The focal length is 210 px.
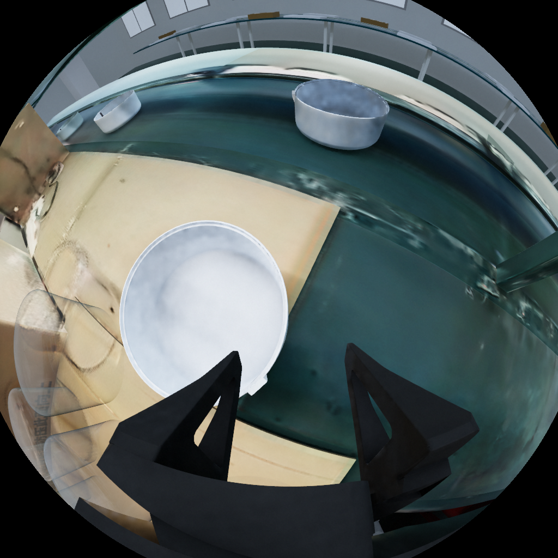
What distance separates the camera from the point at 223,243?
0.24 meters

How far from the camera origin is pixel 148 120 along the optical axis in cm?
42.0

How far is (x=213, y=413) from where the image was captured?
20.5 cm

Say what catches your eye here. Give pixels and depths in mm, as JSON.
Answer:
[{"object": "clear cup", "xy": [60, 347], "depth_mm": 127}, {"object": "green pole", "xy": [516, 271], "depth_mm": 181}, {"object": "white bowl", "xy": [189, 299], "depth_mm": 250}]

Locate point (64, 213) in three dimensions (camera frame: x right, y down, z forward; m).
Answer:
(-0.572, -0.174, 0.340)

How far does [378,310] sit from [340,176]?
0.21 m

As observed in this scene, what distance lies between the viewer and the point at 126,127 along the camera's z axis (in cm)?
43.0

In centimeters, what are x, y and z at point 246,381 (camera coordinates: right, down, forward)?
(-3.6, 11.1, 20.9)

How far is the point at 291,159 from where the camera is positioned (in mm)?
316

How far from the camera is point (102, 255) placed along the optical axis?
11.25 inches

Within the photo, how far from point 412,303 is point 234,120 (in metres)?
0.48

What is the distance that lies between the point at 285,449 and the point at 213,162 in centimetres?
43.8

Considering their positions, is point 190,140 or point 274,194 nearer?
point 274,194

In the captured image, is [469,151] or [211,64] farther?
[211,64]

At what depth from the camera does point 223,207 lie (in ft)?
0.94

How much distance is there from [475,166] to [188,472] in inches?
26.10

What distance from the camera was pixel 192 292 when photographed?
0.829 ft

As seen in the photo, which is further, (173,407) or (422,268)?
(422,268)
